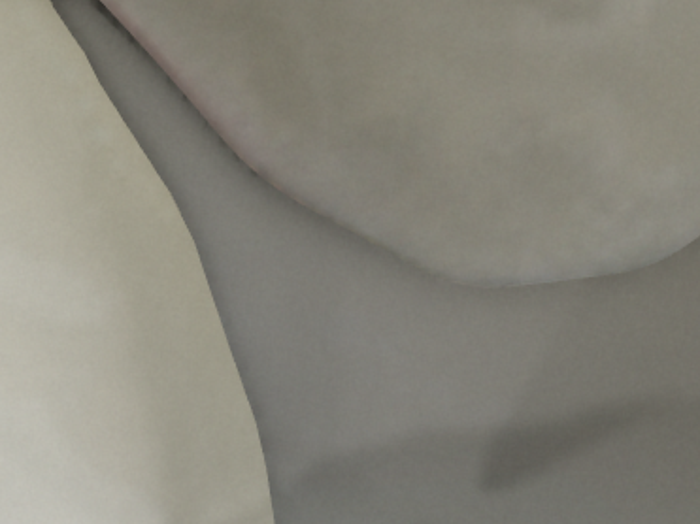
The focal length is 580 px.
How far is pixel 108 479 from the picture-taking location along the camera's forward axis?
68 millimetres

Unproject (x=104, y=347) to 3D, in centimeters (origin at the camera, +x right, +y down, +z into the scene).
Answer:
(-2.7, 1.0, 6.0)

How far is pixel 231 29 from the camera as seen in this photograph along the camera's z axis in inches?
1.72

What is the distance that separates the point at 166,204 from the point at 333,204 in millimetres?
17

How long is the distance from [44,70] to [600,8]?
51mm

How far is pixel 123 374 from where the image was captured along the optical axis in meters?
0.062

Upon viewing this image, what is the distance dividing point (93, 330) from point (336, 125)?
3.5 centimetres

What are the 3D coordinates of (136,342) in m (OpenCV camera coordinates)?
(-0.023, 0.009, 0.060)

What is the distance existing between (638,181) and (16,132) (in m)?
0.063

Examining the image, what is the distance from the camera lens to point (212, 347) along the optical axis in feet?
0.209

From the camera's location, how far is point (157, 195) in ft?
0.182

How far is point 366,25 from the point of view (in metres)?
0.043

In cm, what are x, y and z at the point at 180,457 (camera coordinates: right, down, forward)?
(-2.1, 2.5, 6.9)

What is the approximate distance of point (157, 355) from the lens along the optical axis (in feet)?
0.203

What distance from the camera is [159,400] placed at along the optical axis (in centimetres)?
6.5

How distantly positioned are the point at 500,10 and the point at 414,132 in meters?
0.013

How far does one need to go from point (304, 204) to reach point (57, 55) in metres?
0.029

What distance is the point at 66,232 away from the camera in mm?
54
